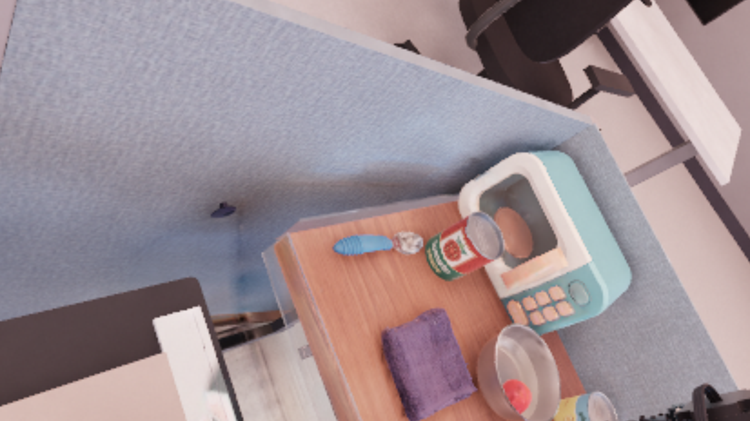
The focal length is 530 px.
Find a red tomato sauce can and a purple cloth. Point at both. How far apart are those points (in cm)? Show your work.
Red tomato sauce can: at (469, 247), depth: about 63.8 cm
Purple cloth: at (436, 378), depth: about 58.7 cm
Offset across the image: about 14.7 cm
Depth offset = 63.8 - 58.7 = 5.1 cm
Total distance = sqrt(offset across the image^2 + depth offset^2) = sqrt(14.7^2 + 5.1^2) = 15.6 cm
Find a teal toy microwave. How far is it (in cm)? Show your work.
Pixel: (560, 220)
Edges: (503, 160), (583, 321)
Span in the image = sqrt((583 - 503)^2 + (321 - 160)^2) = 180 px
True span: about 23.4 cm
Distance from the camera = focal length * true span / span in the image = 530 * 23.4 / 180 = 68.9 cm
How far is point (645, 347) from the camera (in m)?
0.728
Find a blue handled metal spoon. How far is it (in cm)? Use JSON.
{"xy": [362, 244], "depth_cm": 60.4}
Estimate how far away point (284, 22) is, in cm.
42.1
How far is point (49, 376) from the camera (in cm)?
38.3
